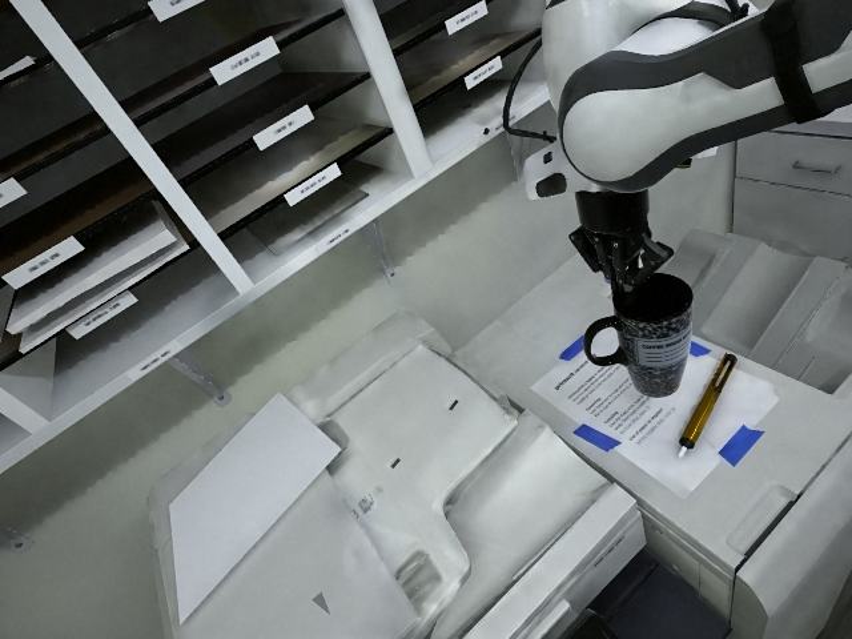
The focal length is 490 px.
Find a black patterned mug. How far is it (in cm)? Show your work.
Location: (656, 309)
Endpoints: (626, 368), (682, 279)
Size in pixels = √((682 − 626)² + (368 − 279)²) = 105 px
True size ≈ 13.0 cm
Depth = focal length × true size ÷ size in pixels = 490 × 13.0 ÷ 105 = 60.7 cm
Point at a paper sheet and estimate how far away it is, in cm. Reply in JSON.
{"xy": [205, 507], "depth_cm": 67.5}
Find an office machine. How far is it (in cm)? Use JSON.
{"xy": [429, 457], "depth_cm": 64.0}
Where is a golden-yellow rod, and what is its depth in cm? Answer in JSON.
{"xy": [728, 361], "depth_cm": 71.5}
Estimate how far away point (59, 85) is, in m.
0.628
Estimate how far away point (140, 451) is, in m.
0.882
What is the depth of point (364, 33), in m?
0.516
